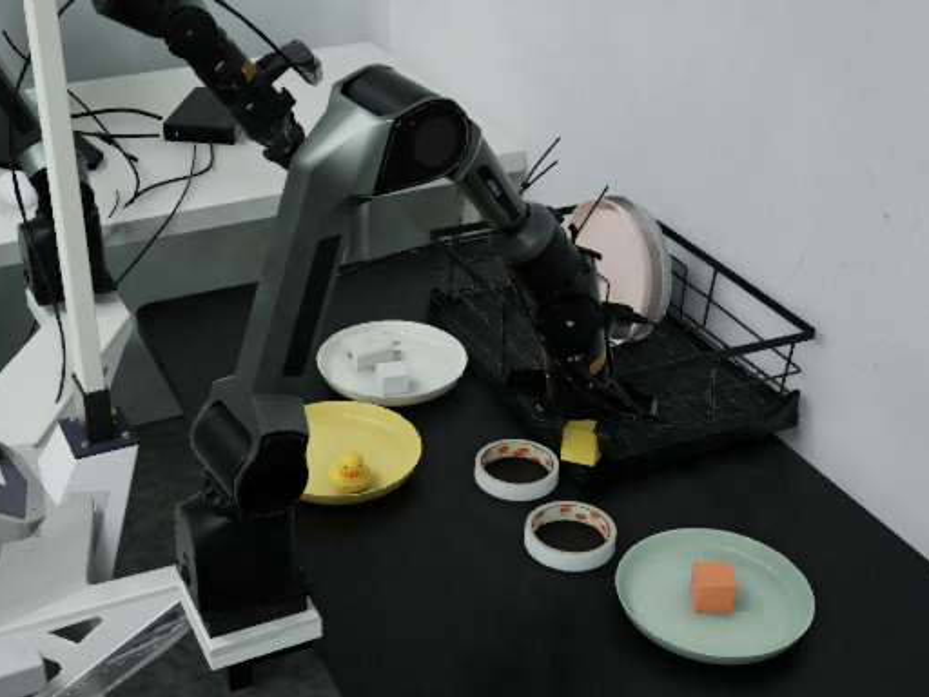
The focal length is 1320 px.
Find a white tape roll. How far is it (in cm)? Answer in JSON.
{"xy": [581, 561], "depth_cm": 129.6}
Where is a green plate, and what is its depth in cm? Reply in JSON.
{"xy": [777, 614], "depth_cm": 124.4}
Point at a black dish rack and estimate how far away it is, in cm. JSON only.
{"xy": [752, 347], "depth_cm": 143.5}
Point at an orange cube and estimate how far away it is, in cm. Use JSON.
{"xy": [712, 598], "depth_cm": 123.2}
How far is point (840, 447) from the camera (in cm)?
148.1
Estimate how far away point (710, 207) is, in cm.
160.6
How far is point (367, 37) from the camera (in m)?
2.469
